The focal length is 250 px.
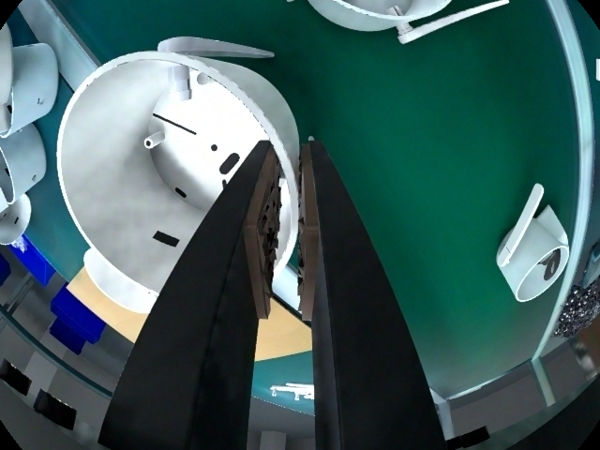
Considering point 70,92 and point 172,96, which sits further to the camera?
point 70,92

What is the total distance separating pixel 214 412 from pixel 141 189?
0.387 ft

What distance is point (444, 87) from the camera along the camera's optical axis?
5.77 inches

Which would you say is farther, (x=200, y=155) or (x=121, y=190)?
(x=200, y=155)

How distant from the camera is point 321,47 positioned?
0.458ft

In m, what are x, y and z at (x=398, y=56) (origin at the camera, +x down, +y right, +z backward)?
(-0.121, 0.071, -0.138)

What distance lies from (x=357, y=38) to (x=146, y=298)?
30.6 centimetres

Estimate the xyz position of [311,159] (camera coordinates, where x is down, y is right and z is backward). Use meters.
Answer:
(-0.016, 0.003, -0.058)

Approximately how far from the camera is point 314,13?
125 millimetres

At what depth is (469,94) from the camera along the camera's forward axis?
0.146 meters

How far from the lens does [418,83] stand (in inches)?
5.84

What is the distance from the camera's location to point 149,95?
0.274 feet

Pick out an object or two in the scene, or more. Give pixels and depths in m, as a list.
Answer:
- white housing (535,246): 0.175 m
- white stick (519,228): 0.182 m
- white bar (228,50): 0.086 m

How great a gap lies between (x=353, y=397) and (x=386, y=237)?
0.229 m

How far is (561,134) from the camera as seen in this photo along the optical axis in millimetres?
144

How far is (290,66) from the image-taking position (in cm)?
14.9

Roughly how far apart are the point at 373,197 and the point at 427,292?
0.536ft

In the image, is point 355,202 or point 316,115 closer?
point 316,115
